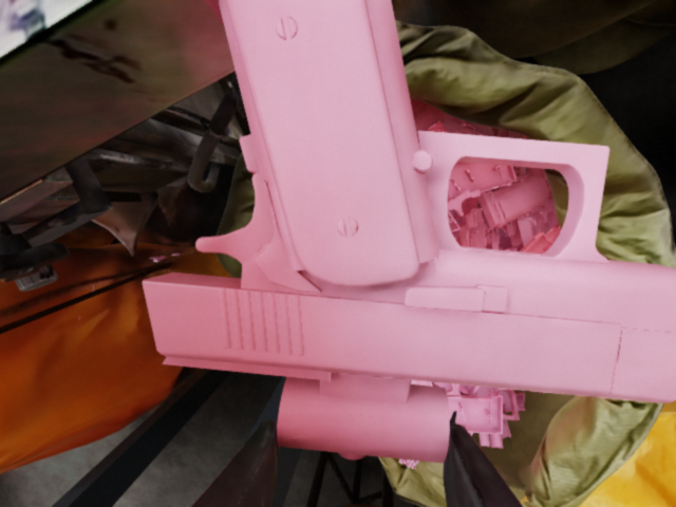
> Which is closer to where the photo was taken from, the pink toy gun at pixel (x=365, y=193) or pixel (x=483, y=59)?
the pink toy gun at pixel (x=365, y=193)
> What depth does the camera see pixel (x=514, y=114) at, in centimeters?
27.6 cm
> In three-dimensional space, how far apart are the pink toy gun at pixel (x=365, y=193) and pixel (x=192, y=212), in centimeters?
108.5 cm
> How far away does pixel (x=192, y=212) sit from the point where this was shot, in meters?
1.058 m
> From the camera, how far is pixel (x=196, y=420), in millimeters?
1169 mm
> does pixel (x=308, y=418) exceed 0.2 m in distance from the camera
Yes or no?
no
